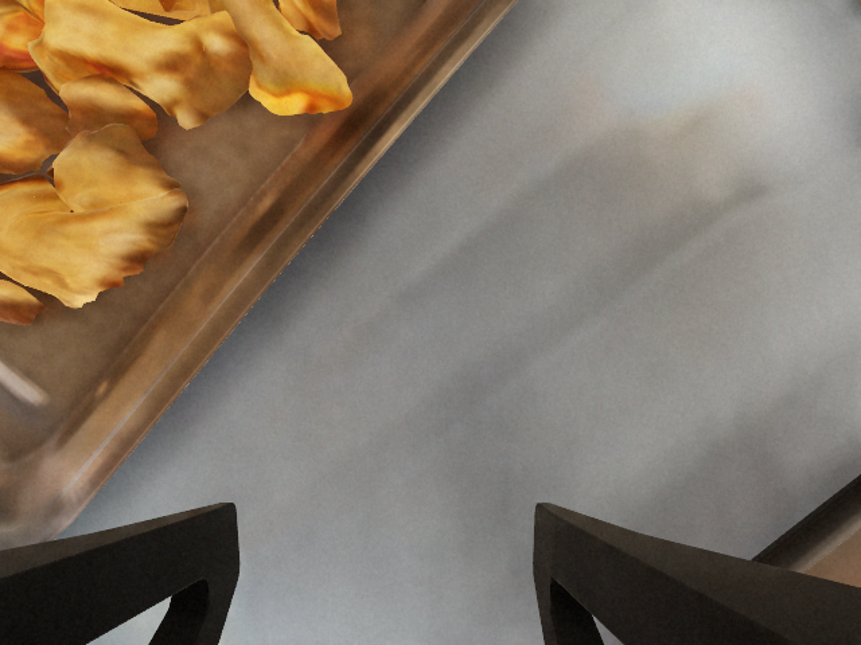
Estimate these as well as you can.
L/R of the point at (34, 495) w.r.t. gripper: left
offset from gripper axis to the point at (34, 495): 109mm to the left; 25mm down
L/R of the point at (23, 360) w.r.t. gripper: left
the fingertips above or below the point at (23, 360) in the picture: below
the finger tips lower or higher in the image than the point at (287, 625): higher
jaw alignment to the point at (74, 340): 107mm to the left; 16mm up
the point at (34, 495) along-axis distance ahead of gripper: 64mm
